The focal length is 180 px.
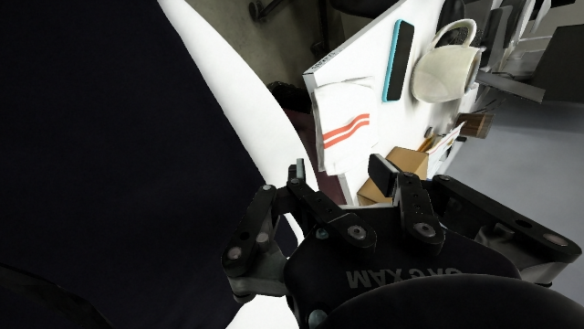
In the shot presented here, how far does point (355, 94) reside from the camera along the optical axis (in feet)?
0.961

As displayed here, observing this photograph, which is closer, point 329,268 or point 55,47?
point 329,268

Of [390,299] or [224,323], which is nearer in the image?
[390,299]

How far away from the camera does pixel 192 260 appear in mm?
210

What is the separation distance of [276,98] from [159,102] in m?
0.680

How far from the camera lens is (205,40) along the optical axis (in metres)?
0.162

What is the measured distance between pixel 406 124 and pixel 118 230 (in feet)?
1.966

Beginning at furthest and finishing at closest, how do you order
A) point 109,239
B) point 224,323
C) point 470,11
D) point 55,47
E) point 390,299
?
point 470,11
point 224,323
point 109,239
point 55,47
point 390,299

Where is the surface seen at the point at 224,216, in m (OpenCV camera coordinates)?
(-0.082, 0.063, 0.220)

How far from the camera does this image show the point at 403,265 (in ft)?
0.218

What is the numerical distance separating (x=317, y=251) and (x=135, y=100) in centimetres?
17.2

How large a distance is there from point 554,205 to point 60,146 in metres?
1.178

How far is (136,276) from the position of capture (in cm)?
17.8

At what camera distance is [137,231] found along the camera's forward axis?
16.8 cm

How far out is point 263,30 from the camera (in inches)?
35.47

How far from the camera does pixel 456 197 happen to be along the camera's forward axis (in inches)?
3.88

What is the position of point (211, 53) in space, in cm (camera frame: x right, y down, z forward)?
(-7.5, -10.3, 16.8)
